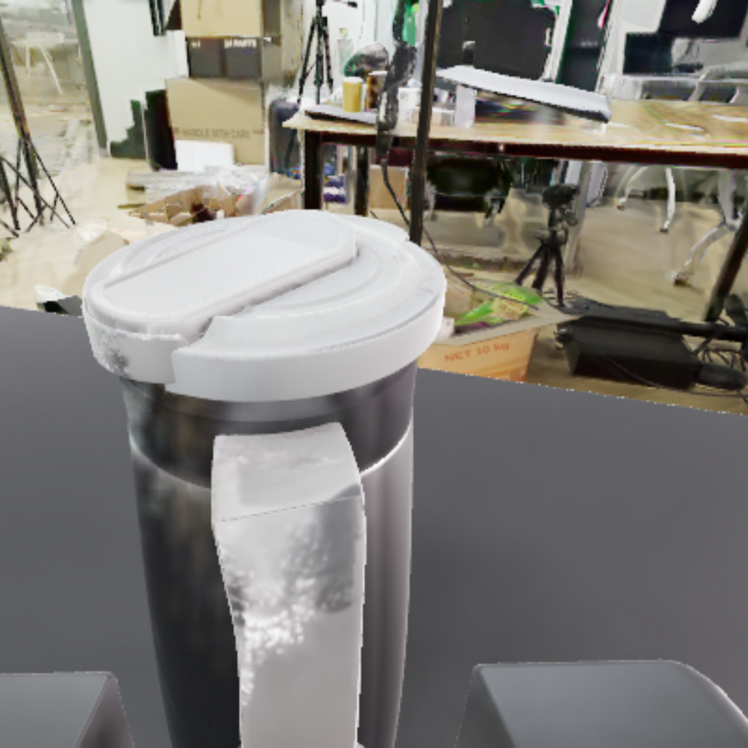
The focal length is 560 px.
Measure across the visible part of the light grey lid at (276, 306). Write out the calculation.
True size ≈ 7.7 cm
Endpoints: (88, 330), (444, 286)
Size in pixels = √((444 - 88)² + (330 - 286)²) = 359 px
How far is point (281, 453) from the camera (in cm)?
11.1
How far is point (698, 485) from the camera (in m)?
0.407
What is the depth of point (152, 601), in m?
0.168
